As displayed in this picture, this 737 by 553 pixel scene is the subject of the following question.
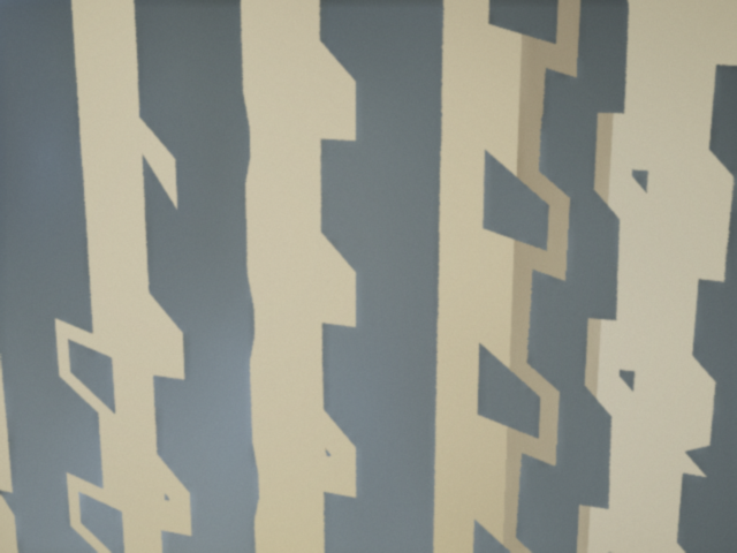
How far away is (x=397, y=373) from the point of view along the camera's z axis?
1.152 metres

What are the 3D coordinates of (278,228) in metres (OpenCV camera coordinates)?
(-0.042, -0.022, 1.194)

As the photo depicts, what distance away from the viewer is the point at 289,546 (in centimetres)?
129.0

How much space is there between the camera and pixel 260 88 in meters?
1.161

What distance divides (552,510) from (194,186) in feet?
0.738

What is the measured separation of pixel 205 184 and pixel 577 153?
216mm

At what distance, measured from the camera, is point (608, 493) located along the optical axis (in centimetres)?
110.4

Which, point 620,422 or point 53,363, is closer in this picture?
point 620,422

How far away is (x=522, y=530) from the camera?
3.763 feet

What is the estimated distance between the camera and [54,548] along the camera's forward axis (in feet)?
4.512

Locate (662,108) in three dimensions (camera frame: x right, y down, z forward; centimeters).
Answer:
(11.9, -6.8, 102.6)

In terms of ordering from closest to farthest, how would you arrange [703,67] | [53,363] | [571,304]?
[703,67] → [571,304] → [53,363]

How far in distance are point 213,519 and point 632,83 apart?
1.214ft

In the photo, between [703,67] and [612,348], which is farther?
[612,348]

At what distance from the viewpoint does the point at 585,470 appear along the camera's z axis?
1107mm

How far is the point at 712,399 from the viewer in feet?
3.531

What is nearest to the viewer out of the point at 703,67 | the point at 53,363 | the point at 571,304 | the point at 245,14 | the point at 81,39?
the point at 703,67

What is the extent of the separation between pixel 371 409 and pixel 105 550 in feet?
0.897

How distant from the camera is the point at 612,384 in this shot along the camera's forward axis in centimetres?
110.7

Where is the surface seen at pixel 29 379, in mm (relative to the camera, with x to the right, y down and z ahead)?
(-177, 54, 1323)

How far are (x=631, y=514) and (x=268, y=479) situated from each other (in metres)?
0.220

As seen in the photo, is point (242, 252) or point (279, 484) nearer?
point (242, 252)

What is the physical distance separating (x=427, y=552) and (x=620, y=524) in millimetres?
101
